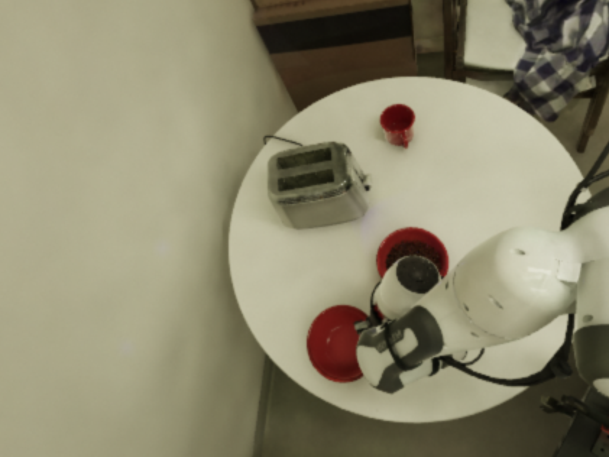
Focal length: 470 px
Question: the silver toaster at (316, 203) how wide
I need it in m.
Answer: 0.27 m.

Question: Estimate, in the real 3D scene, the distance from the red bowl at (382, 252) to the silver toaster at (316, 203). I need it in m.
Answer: 0.20 m.

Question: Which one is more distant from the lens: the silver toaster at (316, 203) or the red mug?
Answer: The red mug.

